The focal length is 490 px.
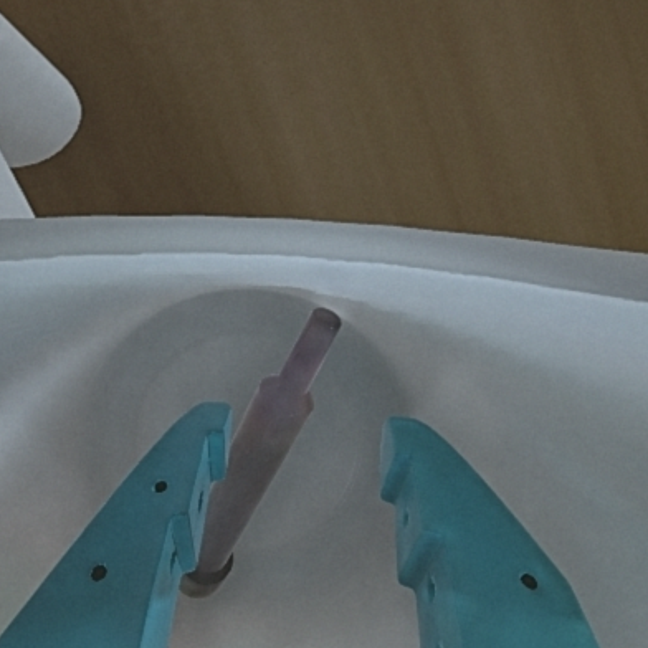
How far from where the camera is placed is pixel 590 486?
0.064 m

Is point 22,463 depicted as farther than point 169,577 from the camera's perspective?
Yes

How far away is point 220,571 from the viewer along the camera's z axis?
12.3 centimetres

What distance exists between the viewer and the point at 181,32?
0.115 m

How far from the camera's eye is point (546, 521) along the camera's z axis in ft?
0.265

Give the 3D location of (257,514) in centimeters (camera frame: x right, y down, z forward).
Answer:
(-2.1, 5.2, 13.6)

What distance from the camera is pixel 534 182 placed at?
0.135 metres

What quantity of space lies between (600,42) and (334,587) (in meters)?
0.154

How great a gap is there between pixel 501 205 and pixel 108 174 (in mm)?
102

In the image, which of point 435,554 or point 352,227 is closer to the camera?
point 352,227

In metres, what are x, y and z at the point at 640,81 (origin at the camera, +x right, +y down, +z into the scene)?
(0.076, -0.061, 0.135)

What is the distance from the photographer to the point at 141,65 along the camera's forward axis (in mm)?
115

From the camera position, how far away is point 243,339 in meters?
0.128

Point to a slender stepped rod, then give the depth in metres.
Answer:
[247,488], 0.105 metres

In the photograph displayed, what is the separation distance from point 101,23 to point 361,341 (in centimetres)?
10.3

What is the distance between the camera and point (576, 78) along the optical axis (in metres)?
0.132

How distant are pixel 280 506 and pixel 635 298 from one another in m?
0.128
